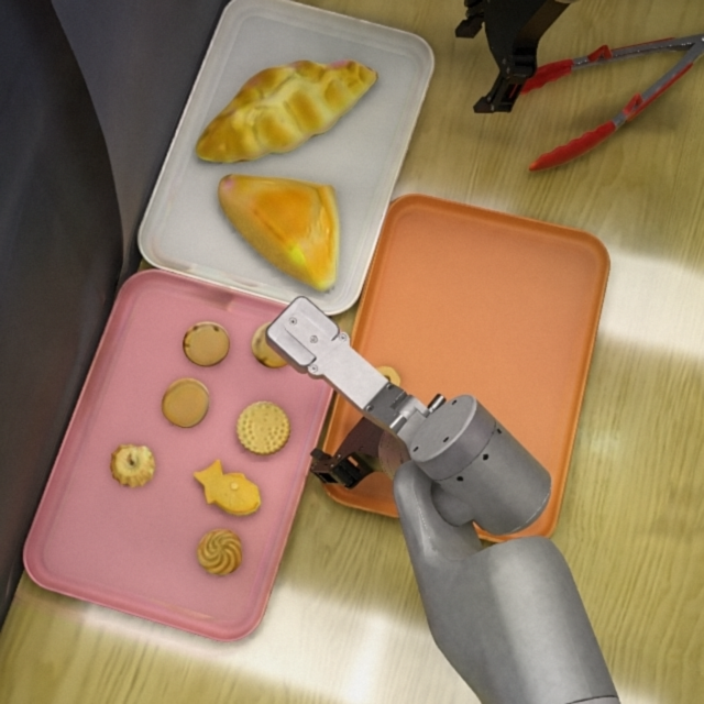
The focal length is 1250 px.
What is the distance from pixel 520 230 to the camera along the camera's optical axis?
3.839 ft

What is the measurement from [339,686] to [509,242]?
43.4cm

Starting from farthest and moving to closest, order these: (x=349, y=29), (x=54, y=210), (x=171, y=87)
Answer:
1. (x=349, y=29)
2. (x=171, y=87)
3. (x=54, y=210)

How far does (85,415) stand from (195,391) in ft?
0.331

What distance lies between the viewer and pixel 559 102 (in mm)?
1216

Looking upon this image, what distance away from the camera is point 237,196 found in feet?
3.780

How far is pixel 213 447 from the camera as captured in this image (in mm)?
1118

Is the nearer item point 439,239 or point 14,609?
point 14,609

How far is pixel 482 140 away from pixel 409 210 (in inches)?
4.10

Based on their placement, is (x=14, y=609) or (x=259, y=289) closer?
(x=14, y=609)

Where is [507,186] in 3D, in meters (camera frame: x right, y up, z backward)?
(0.149, 0.158, -1.192)

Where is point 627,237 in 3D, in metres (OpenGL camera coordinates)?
(0.260, 0.109, -1.176)

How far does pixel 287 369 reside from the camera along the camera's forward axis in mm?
1138

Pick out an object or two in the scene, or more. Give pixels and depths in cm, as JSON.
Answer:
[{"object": "pink tray", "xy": [83, 503], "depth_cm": 110.4}, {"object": "golden croissant", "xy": [281, 91], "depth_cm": 117.2}, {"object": "yellow flower-edged cookie", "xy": [135, 462], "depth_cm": 110.5}, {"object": "golden triangular pastry", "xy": [301, 217], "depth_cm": 113.5}, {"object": "brown round cookie", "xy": [177, 400], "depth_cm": 112.2}, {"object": "yellow textured round cookie", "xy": [265, 426], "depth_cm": 111.0}]

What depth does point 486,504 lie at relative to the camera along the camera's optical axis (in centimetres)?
81.0

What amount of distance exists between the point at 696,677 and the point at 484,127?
54.3 centimetres

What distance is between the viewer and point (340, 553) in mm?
1093

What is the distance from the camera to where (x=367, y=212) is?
118.1cm
